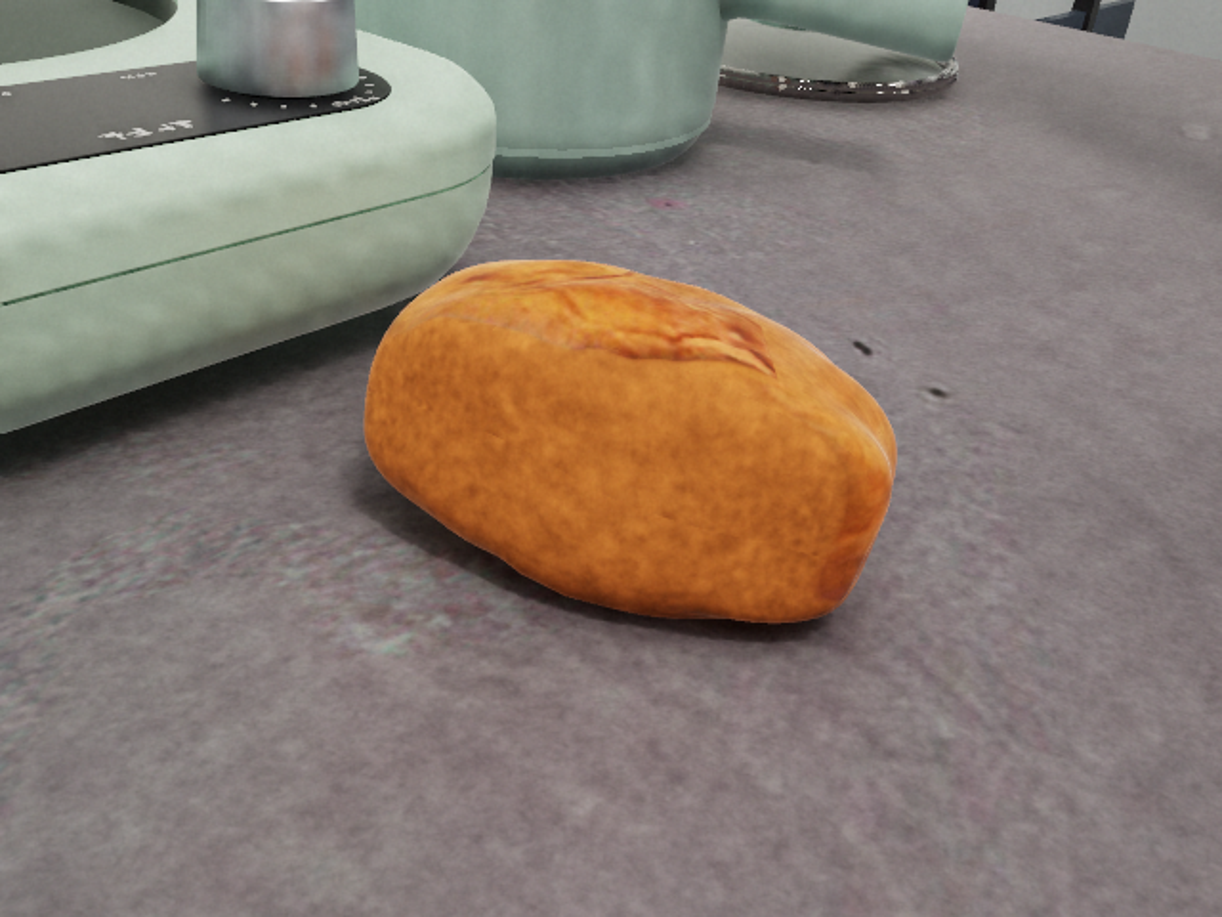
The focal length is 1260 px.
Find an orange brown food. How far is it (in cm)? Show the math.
Location: (537, 377)
Edge pixels: (368, 375), (889, 506)
Size in pixels = √((889 − 368)² + (506 − 375)²) = 537 px
Real size ≈ 8.9 cm
Depth = focal length × real size ÷ size in pixels = 1260 × 8.9 ÷ 537 = 20.9 cm
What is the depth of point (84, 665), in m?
0.191
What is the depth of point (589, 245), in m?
0.367
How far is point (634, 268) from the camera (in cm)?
35.5
